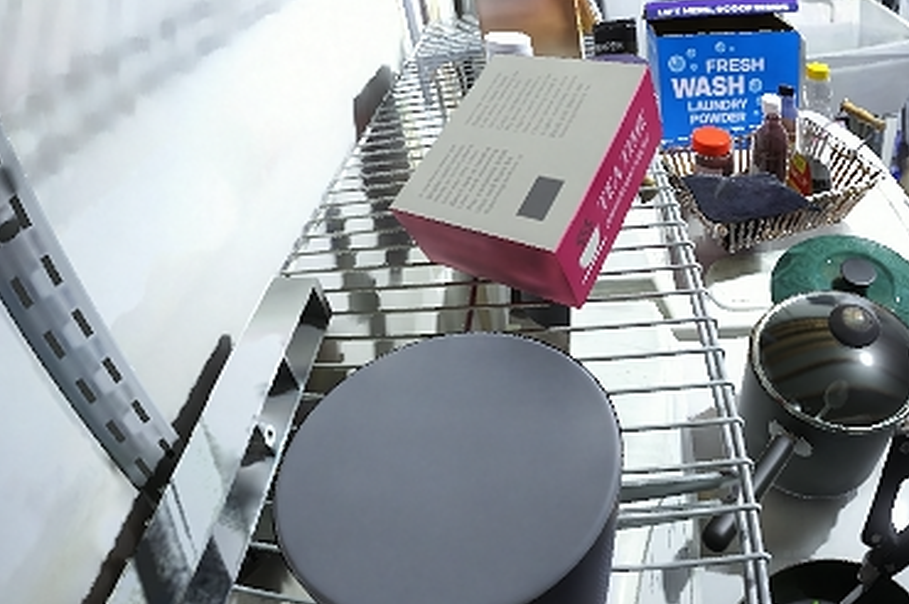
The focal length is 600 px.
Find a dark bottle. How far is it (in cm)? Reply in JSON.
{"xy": [762, 143], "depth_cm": 79.2}
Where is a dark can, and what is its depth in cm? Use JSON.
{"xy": [396, 475], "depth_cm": 12.9}
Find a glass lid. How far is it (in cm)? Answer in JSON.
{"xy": [811, 347], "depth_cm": 45.5}
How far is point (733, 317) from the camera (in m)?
0.696
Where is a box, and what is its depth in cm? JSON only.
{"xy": [534, 160], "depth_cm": 34.9}
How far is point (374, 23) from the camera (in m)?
0.825
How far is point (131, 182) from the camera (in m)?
0.329
